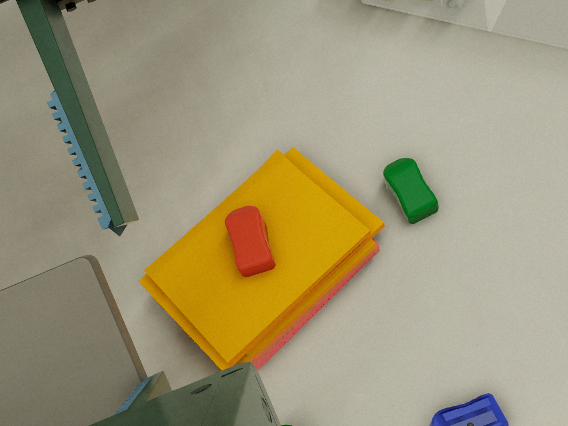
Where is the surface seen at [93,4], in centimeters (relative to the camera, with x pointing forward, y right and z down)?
(61.8, -14.2, -15.6)

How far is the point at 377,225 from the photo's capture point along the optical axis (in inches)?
17.51

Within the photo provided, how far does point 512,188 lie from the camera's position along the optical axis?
0.46m

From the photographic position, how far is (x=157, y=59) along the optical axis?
1.887ft

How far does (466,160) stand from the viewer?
47.8 cm

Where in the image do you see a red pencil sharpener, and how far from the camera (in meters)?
(248, 263), 0.431 meters

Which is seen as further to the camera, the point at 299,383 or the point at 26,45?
the point at 26,45

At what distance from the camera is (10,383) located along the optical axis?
0.26 metres

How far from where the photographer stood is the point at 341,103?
1.704ft

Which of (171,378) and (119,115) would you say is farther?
(119,115)

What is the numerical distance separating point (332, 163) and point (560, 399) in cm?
18.7

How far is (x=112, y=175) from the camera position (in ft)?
0.89

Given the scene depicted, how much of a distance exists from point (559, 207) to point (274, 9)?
0.24 m

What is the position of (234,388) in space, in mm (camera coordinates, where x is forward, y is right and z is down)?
(146, -9, 31)

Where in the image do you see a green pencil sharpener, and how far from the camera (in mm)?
(398, 173), 463 mm

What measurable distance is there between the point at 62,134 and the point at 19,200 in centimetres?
5.4

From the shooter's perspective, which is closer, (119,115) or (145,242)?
(145,242)

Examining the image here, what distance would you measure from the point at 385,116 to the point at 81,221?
0.20 metres

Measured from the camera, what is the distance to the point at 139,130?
54.8 cm
